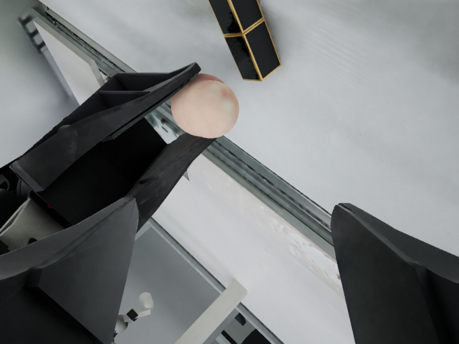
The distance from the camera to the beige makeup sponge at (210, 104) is 0.209 m.
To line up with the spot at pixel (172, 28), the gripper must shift left.
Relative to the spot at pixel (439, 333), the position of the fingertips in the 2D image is higher.
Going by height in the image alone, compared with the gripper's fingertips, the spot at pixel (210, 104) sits higher.
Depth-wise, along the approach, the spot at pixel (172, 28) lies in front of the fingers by 0.255 m.
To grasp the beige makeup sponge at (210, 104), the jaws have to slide left.
